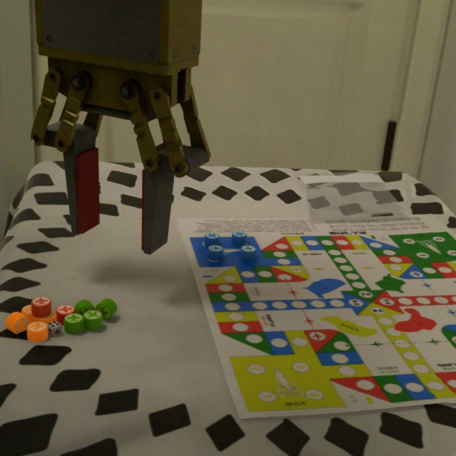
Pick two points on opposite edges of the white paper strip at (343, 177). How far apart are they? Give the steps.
Real size ≈ 8.4 cm
Edges: (300, 179), (380, 177)
Size in pixels = √((380 - 300)² + (179 - 177)²) = 80 px
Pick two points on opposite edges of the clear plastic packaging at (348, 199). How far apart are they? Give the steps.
Real size ≈ 8.7 cm
Edges: (306, 200), (395, 198)
Size in pixels = √((395 - 306)² + (200 - 198)²) = 89 px
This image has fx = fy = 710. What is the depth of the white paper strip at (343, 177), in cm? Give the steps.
Depth = focal length · real size / size in pixels = 710 · 8.4 / 80 = 74.5 cm
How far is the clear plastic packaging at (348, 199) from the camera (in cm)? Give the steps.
Depth = focal length · real size / size in pixels = 710 · 8.7 / 89 = 69.4 cm
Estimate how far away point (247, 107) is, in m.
1.546
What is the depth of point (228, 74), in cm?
150.9
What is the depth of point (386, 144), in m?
1.622
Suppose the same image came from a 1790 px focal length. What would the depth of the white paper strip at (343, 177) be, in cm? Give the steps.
Depth = focal length · real size / size in pixels = 1790 · 8.4 / 80 = 187.9 cm
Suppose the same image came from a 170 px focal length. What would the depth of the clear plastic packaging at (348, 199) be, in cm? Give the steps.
Depth = focal length · real size / size in pixels = 170 · 8.7 / 89 = 16.6 cm
